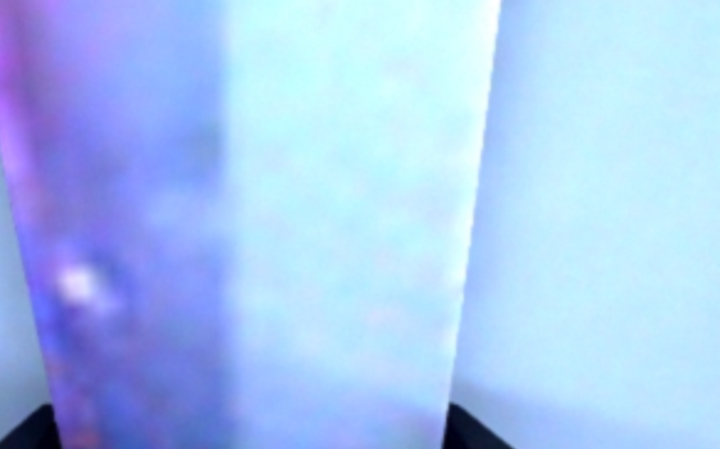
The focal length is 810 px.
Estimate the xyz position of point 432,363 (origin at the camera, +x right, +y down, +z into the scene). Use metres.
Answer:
(0.008, 0.015, 0.089)

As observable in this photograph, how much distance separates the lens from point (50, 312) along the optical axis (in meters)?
0.079

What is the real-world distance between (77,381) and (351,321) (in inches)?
1.20

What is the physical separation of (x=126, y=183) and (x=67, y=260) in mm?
11

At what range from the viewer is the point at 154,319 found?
0.267ft

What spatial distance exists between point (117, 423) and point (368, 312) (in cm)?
3.2

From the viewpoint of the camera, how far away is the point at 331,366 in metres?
0.088

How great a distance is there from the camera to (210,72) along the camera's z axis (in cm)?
6.8

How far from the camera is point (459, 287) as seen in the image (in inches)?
3.31

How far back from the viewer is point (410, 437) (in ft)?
0.313

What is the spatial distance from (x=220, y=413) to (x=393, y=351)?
0.021 metres

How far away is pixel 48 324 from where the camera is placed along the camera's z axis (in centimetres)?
8.0

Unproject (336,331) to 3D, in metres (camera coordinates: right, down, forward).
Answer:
(-0.003, 0.011, 0.085)

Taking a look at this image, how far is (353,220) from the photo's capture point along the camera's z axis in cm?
7.8

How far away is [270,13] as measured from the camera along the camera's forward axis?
0.066 m

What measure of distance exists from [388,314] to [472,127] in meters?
0.022

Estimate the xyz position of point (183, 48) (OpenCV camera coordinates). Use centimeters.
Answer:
(-1.5, -1.5, 6.6)

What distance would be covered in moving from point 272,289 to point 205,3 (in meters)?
0.030
